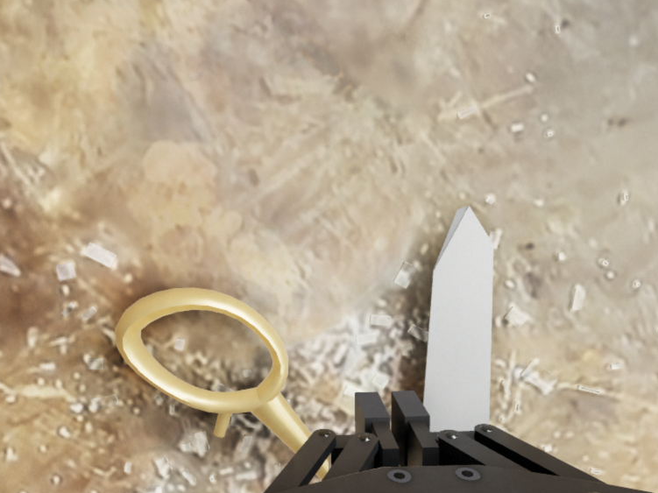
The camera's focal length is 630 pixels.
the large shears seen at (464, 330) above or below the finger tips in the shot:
above
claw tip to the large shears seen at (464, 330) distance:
0.04 m
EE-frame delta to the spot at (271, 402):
left 0.03 m, up 0.00 m, forward 0.01 m
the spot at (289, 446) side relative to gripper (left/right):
left
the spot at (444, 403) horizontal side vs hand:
right
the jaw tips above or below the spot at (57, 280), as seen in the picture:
below
